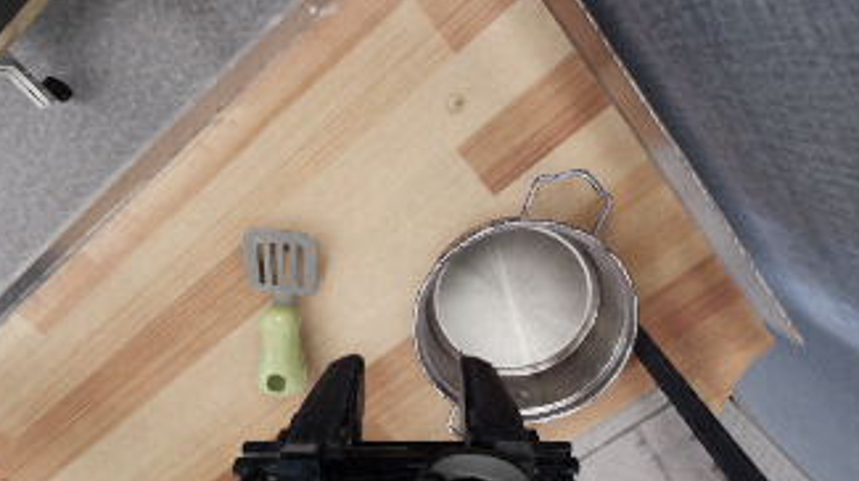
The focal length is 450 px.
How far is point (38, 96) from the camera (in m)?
0.705
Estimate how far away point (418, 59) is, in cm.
19.4
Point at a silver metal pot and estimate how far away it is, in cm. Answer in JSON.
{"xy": [543, 305], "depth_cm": 22.5}
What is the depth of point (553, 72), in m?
0.195
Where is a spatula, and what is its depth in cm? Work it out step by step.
Position in the image: (284, 344)
Endpoints: (277, 230), (295, 393)
Apparent size = sqrt((295 - 277)^2 + (393 - 230)^2) = 164 px
Physical size ≈ 8.1 cm
Distance = focal length * physical size / apparent size = 450 * 8.1 / 164 = 22.2 cm
